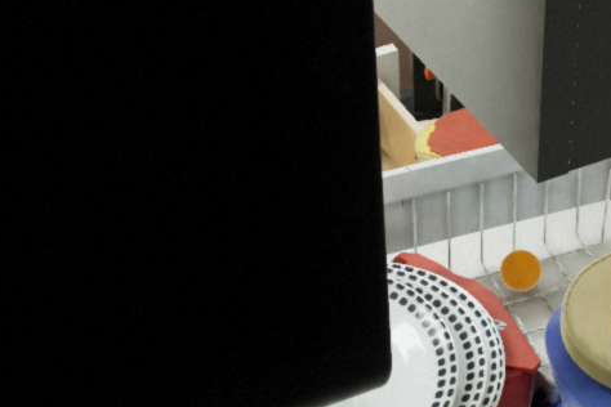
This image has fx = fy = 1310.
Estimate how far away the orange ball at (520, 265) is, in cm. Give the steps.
True size ≈ 3.9 cm
Opposite edges: (520, 250), (520, 291)
Apparent size = 291 - 250 = 41 px
Distance = focal length * true size / apparent size = 1310 * 3.9 / 41 = 124.6 cm
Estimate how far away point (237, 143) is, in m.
0.553
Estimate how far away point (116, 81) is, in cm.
51.2
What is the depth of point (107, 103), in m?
0.516
